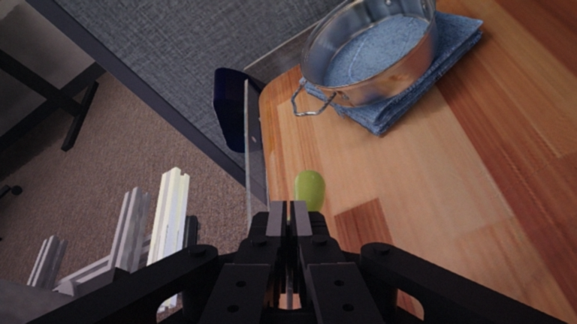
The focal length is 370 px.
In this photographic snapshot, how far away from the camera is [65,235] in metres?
1.638

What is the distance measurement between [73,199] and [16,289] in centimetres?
177.6

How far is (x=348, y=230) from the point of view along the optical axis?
0.721 ft

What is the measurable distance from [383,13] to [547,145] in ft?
0.519

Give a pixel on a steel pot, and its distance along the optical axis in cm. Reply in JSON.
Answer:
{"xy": [336, 28], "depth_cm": 29.3}

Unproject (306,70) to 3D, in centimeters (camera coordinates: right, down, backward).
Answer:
(1.3, -6.7, -27.1)

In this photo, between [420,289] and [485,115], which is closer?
[420,289]

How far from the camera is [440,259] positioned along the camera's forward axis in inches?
7.15

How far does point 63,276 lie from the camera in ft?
4.777

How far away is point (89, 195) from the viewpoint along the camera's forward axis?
5.682 feet

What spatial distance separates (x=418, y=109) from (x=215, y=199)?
1009 mm

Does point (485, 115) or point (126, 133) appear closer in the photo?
point (485, 115)

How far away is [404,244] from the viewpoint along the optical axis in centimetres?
19.6

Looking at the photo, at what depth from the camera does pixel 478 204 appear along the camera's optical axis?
0.186 m

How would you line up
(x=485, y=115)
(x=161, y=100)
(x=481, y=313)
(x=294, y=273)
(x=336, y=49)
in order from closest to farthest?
(x=481, y=313)
(x=294, y=273)
(x=485, y=115)
(x=336, y=49)
(x=161, y=100)

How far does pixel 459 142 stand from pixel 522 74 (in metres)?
0.054

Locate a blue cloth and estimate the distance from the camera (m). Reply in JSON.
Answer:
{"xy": [449, 45], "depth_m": 0.238}

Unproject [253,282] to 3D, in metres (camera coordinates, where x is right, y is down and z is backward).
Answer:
(-0.008, 0.028, -0.086)

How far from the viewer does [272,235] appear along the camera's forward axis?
0.123 metres
